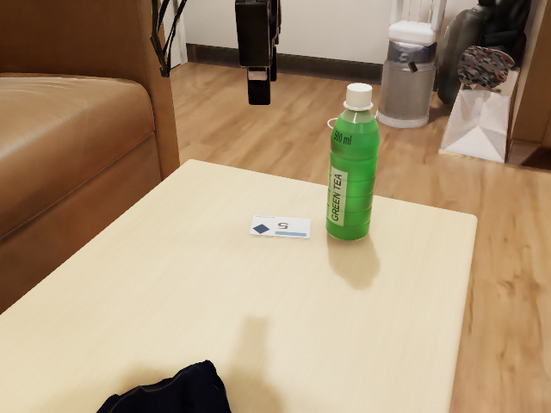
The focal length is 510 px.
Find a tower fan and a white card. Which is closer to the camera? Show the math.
Tower fan: at (417, 86), depth ≈ 200.8 cm
White card: at (280, 224), depth ≈ 74.0 cm
Comparison: 74.0 < 200.8
Answer: white card
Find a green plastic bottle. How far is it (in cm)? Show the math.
Position in the image: (356, 140)
Opposite edges: (328, 173), (375, 176)
Apparent size = √((375 − 328)² + (176 − 173)²) = 47 px
Real size ≈ 6.0 cm
Depth = focal length × real size / apparent size = 510 × 6.0 / 47 = 65.1 cm
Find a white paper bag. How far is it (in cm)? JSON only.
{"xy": [476, 136], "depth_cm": 186.3}
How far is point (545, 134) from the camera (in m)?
1.73
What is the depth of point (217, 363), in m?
0.53
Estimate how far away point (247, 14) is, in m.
0.43
